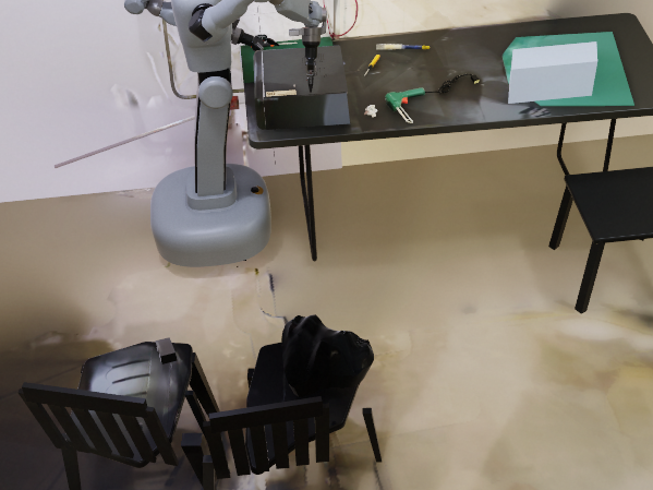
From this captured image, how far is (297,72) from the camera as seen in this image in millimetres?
4085

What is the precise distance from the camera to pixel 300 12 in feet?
12.104

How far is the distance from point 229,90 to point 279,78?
0.215m

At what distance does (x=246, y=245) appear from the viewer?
14.726 ft

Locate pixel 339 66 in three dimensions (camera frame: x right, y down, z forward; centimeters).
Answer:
(5.5, -75.1, 411.2)

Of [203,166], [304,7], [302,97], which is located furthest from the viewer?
[203,166]

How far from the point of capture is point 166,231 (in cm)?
445.2

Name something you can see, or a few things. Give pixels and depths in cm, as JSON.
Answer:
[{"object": "grey computer case", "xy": [314, 112], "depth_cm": 401.6}]

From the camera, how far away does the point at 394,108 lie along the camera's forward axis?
4.113 m

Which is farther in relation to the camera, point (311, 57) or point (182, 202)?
point (182, 202)

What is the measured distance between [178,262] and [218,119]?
73.4cm

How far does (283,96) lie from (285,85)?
0.250ft

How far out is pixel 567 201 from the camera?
441.8 centimetres

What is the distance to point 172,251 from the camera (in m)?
4.479

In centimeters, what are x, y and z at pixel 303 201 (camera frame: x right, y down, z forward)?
(-11.6, -22.0, 494.3)

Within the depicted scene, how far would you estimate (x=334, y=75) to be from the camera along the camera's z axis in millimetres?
4057

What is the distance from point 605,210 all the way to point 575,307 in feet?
1.504

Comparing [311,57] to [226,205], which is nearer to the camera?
[311,57]
